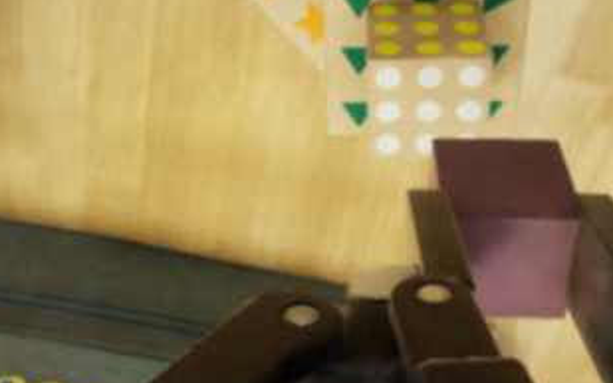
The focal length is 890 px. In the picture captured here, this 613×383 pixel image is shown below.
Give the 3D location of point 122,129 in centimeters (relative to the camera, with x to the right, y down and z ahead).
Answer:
(-8.6, -2.9, 41.2)

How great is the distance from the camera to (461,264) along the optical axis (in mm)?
140

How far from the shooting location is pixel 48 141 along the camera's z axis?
41.8 cm

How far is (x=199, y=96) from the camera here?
1.306ft

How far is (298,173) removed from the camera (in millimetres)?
424

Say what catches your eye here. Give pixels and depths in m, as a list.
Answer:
- small puzzle cube [413, 50]: 0.209 m

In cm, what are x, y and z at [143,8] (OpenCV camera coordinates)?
(-6.9, -7.7, 37.1)

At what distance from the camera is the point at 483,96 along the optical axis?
0.696 ft

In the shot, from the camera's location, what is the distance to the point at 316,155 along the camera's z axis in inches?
16.40

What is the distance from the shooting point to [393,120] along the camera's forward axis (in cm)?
21.7

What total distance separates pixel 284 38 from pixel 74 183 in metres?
0.133

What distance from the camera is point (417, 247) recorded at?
0.147 m

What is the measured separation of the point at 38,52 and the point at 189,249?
12.8cm

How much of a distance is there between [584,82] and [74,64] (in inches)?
8.77
